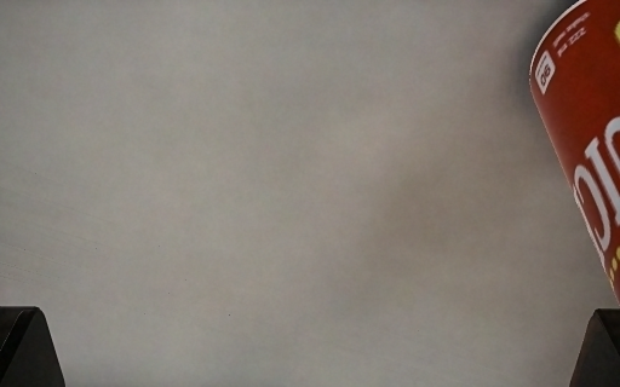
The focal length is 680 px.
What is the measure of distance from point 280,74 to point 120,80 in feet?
0.17

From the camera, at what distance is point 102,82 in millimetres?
226

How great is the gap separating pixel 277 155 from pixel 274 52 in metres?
0.04

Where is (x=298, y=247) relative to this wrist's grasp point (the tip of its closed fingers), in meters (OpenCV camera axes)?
(-0.006, 0.005, 0.167)

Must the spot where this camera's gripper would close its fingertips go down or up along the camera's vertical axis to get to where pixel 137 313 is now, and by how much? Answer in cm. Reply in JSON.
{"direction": "down", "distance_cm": 3.9}

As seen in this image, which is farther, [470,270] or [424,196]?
[470,270]

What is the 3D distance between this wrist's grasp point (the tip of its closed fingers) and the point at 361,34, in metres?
0.12

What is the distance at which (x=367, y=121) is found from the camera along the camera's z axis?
0.24 metres

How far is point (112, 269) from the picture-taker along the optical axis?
0.969 ft

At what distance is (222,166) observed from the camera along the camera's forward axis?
25.4 centimetres

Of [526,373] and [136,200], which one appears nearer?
[136,200]

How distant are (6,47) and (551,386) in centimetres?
31.9

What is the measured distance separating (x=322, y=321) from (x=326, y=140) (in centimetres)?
11.4

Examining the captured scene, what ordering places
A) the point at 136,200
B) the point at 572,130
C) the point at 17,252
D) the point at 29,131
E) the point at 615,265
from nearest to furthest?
the point at 615,265 < the point at 572,130 < the point at 29,131 < the point at 136,200 < the point at 17,252

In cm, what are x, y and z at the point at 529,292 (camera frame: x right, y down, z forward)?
(10.1, 4.6, 31.3)

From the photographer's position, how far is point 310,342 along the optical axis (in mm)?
340

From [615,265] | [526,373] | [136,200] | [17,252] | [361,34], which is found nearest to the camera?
[615,265]

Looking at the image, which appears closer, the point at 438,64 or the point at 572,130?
the point at 572,130

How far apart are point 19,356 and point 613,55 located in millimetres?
160

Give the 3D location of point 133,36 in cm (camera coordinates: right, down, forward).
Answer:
(-5.5, -4.9, 21.4)

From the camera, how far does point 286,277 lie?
0.990 feet

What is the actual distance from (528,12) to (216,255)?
0.16m

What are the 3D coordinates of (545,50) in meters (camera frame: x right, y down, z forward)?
(0.072, -0.044, 0.207)

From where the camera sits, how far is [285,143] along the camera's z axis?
0.25 metres

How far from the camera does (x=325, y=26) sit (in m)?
0.21

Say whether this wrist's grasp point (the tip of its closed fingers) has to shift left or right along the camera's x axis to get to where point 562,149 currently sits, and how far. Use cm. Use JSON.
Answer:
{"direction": "right", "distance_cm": 7.0}

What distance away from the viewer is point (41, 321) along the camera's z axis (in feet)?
0.34
